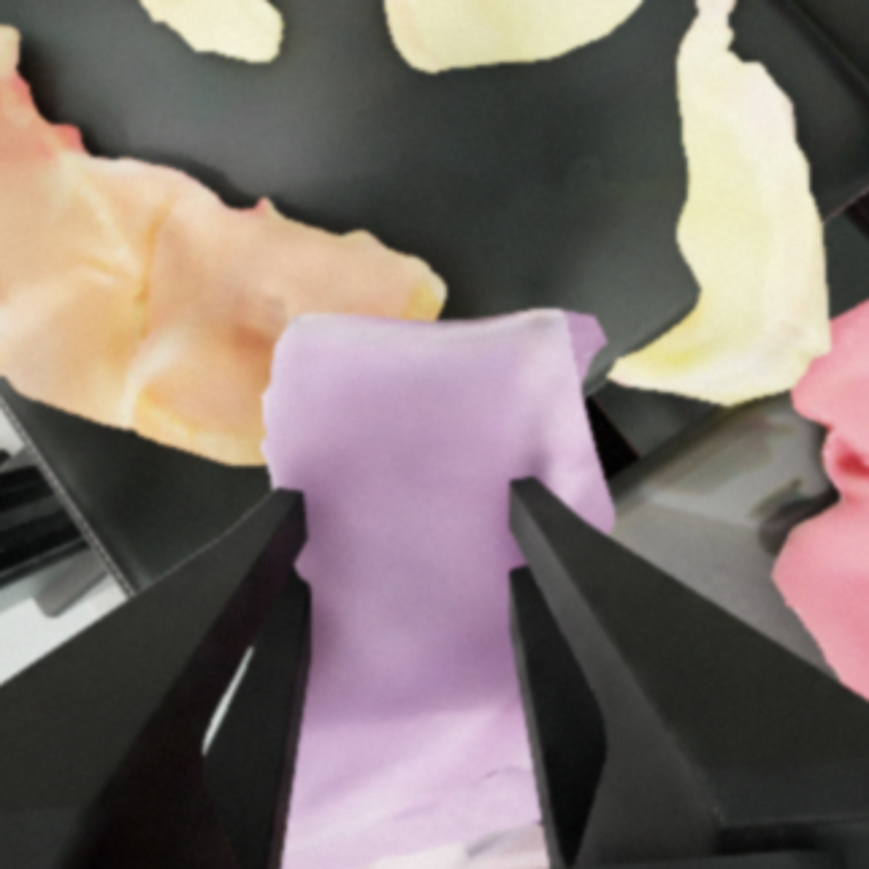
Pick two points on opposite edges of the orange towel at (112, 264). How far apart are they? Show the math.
Physical size ~ 14.9 cm
Opposite edges: (36, 400), (167, 168)
Apparent size = sqrt((167 - 36)**2 + (400 - 168)**2) = 266 px
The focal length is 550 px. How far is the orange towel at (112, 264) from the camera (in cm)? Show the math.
Distance = focal length * physical size / apparent size = 550 * 14.9 / 266 = 30.8 cm
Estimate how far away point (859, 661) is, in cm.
21.4
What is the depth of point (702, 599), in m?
0.060
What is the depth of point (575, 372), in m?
0.104
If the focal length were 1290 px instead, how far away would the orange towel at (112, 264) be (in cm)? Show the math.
Distance = focal length * physical size / apparent size = 1290 * 14.9 / 266 = 72.3 cm
